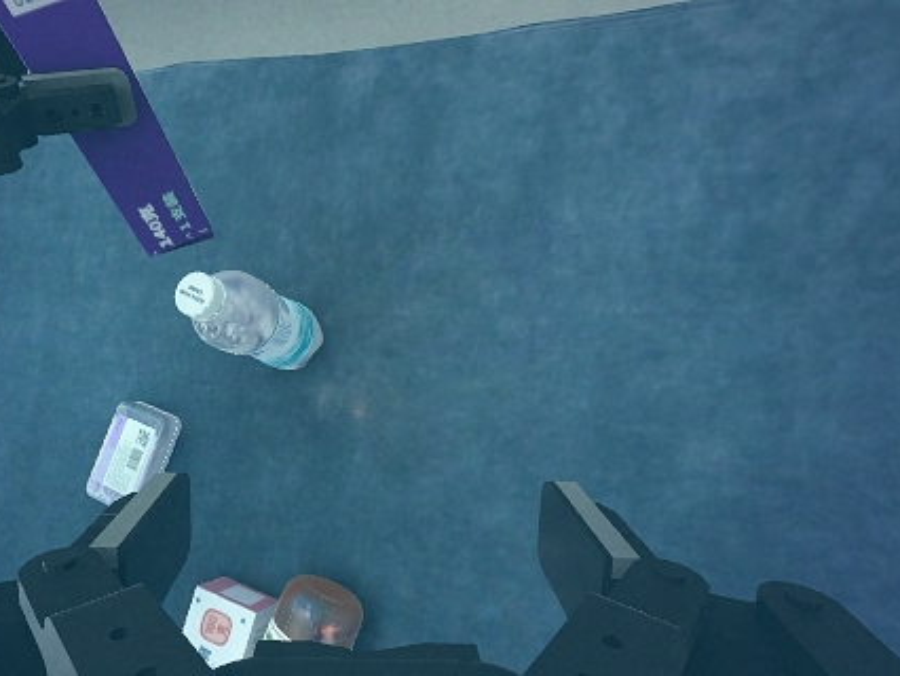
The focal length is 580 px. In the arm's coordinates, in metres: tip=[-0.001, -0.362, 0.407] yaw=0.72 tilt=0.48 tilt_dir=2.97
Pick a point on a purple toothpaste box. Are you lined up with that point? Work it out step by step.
Purple toothpaste box: pixel (155, 182)
Where the gripper would land: (495, 470)
Gap right in the picture ≈ -0.129 m
Gap up in the picture ≈ 0.135 m
Picture right, in the arm's axes = (cos(yaw), sin(yaw)) = (cos(0.72), sin(0.72)) = (0.752, 0.659)
Picture up, in the arm's axes = (-sin(yaw), cos(yaw)) = (-0.659, 0.752)
Move = gap right × picture right + gap up × picture up = -0.129 × (0.752, 0.659) + 0.135 × (-0.659, 0.752) = (-0.186, 0.017) m
Target = tip + move = (-0.001, -0.362) + (-0.186, 0.017) = (-0.187, -0.345) m
Length of the move = √((-0.186)² + 0.017²) = 0.187 m
Lined up (within 0.02 m)? 0.187 ≥ 0.02, so no
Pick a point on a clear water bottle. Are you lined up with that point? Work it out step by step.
Clear water bottle: pixel (254, 320)
Where the gripper would land: (495, 470)
Gap right in the picture ≈ -0.155 m
Gap up in the picture ≈ 0.104 m
Picture right, in the arm's axes = (cos(yaw), sin(yaw)) = (cos(0.72), sin(0.72)) = (0.752, 0.659)
Picture up, in the arm's axes = (-sin(yaw), cos(yaw)) = (-0.659, 0.752)
Move = gap right × picture right + gap up × picture up = -0.155 × (0.752, 0.659) + 0.104 × (-0.659, 0.752) = (-0.185, -0.024) m
Target = tip + move = (-0.001, -0.362) + (-0.185, -0.024) = (-0.186, -0.386) m
Length of the move = √((-0.185)² + (-0.024)²) = 0.187 m
Lined up (within 0.02 m)? 0.187 ≥ 0.02, so no
